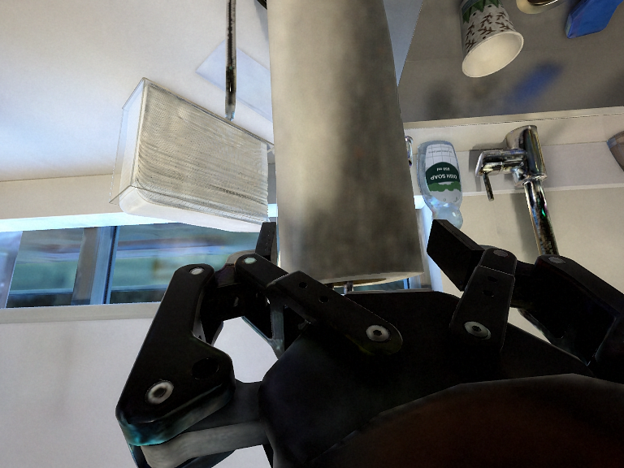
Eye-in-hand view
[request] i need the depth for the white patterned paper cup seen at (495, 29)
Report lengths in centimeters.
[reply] Around 44.6 cm
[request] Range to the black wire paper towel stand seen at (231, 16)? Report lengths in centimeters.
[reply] Around 17.6 cm
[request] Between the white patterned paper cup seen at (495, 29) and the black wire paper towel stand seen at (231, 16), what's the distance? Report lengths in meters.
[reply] Around 0.466 m
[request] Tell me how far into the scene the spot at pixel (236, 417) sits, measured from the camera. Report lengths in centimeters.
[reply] Around 6.4 cm
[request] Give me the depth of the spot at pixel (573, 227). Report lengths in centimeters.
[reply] Around 61.8 cm
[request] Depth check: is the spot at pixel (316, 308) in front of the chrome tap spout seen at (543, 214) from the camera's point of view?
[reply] Yes
